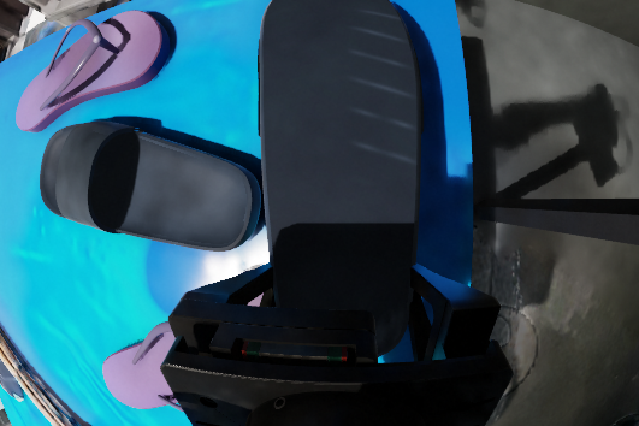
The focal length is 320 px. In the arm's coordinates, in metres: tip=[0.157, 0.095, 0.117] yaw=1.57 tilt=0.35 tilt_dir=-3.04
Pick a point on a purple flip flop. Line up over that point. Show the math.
Purple flip flop: pixel (130, 49)
Spot straight below the gripper: (346, 250)
Error right in the picture ≈ -0.207 m
Error up in the picture ≈ 0.182 m
Picture right, in the arm's axes = (cos(yaw), sin(yaw)) = (cos(1.57), sin(1.57)) = (0.001, 1.000)
Picture up, in the arm's axes = (-sin(yaw), cos(yaw)) = (-1.000, 0.001)
Move = error right × picture right + error up × picture up = -0.207 × (0.001, 1.000) + 0.182 × (-1.000, 0.001) = (-0.182, -0.207) m
Goal = tip + move = (0.157, 0.095) + (-0.182, -0.207) = (-0.025, -0.112) m
Length of the move = √((-0.182)² + (-0.207)²) = 0.276 m
Lined up to begin with (within 0.02 m)? 0.276 ≥ 0.02, so no
